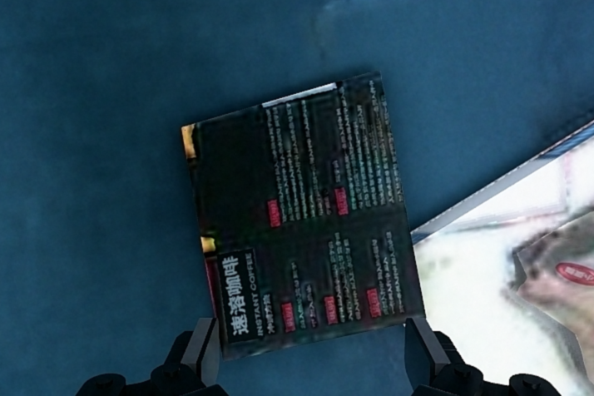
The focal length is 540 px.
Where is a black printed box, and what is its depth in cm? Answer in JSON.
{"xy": [274, 231], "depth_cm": 30.3}
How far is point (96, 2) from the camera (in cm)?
31.2
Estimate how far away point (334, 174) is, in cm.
30.0
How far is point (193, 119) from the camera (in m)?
0.320
